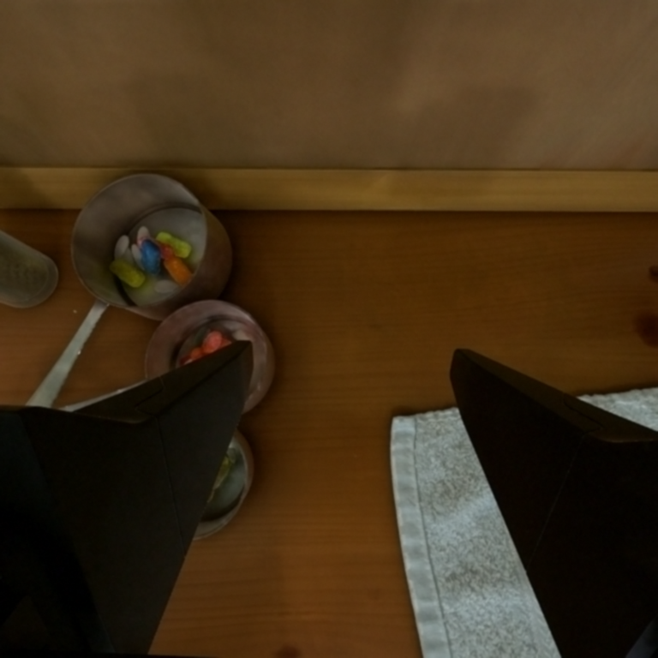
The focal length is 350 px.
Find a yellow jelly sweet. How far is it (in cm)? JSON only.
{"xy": [127, 274], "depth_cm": 23.6}
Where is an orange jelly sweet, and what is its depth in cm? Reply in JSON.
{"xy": [181, 273], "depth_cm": 23.5}
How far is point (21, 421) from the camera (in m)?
0.04
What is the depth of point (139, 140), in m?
0.20
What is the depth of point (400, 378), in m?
0.23
